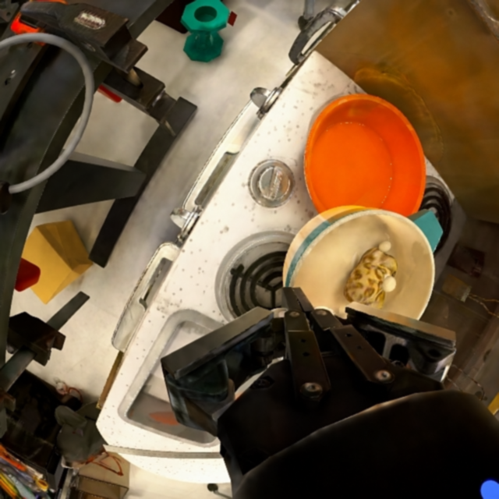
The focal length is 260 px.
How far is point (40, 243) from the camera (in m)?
0.58
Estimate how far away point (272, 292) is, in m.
0.30
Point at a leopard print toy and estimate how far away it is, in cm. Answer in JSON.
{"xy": [383, 265], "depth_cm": 19.6}
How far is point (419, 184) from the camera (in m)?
0.25
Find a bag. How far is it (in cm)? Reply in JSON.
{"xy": [90, 437], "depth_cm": 73.8}
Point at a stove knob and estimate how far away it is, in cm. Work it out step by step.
Position in the image: (271, 180)
Edges: (260, 196), (285, 171)
Size in the image = sqrt((285 - 260)^2 + (196 - 171)^2) = 35 px
Real size: about 3.8 cm
Depth = focal length * real size / size in the image = 260 * 3.8 / 35 = 28.2 cm
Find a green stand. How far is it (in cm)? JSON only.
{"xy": [207, 41], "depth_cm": 63.1}
